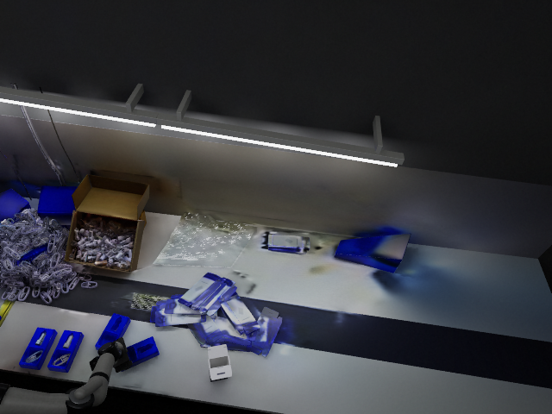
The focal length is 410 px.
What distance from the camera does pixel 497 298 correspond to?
2.20 metres

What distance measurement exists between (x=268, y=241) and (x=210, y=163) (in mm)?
543

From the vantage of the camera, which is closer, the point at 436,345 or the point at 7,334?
the point at 7,334

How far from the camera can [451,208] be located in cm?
215.0

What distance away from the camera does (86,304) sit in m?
1.91

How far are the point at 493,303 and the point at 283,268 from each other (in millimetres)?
1125

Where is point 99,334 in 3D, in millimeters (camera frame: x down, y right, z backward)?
(561, -778, -1824)

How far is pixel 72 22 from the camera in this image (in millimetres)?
1535

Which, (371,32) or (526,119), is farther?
(526,119)

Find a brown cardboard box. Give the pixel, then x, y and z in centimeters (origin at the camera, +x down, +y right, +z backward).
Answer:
(81, 192), at (-6.9, -94.5, -201.0)

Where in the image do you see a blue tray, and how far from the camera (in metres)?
(150,347), 1.799 metres

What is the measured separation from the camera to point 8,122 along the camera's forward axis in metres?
1.90

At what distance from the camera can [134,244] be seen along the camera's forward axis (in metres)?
1.98

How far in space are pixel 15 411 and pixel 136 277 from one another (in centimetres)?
92.1

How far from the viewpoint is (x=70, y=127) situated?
6.224 ft

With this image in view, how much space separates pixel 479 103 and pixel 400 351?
1.15 m

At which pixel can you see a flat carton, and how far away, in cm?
[178,309], 191.7 cm

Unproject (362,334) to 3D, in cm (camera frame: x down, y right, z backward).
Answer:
(60.7, 41.3, -197.3)

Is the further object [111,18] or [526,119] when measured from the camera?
[526,119]

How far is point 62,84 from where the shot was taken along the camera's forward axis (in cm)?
173.5
